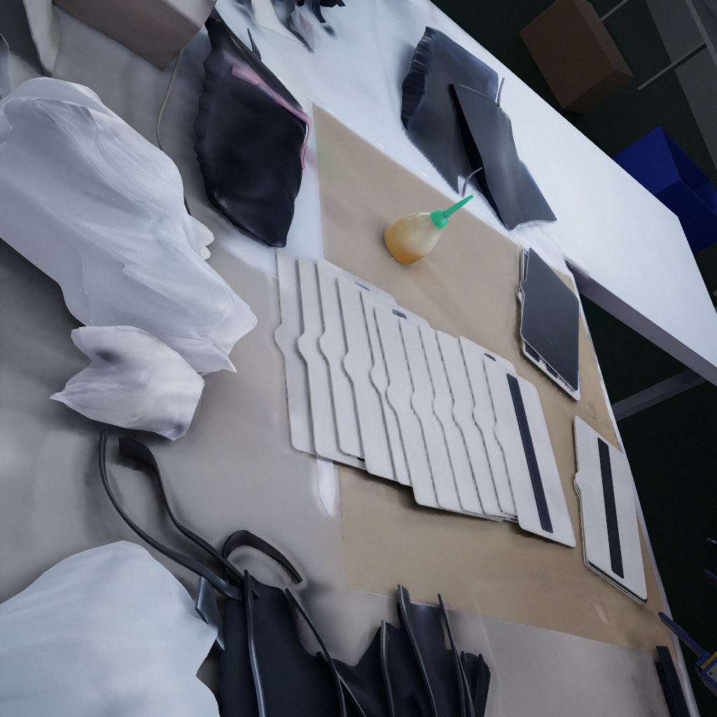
Operator: The white panel @ <548, 515> vs the dark grey panel @ <559, 316>, which is nearer the lens?
Robot: It looks like the white panel is nearer.
Operator: Is the distance from the camera to point <124, 548> greater than the distance to point <633, 399>?
Robot: No.
Operator: What distance separates point <314, 514> from the camera?
Robot: It's roughly 34.2 in from the lens.
Operator: How far does the camera sit from point <17, 559>?
Robot: 24.6 in, roughly.
